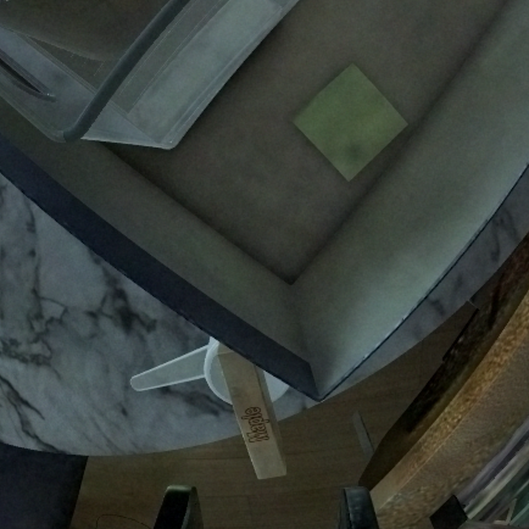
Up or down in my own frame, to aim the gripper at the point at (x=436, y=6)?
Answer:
Up.
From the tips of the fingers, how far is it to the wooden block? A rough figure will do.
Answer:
7 cm.
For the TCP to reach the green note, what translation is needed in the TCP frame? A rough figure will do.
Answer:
5 cm right, 12 cm up and 14 cm forward.
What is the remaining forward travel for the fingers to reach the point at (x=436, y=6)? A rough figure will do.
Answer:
15 cm.
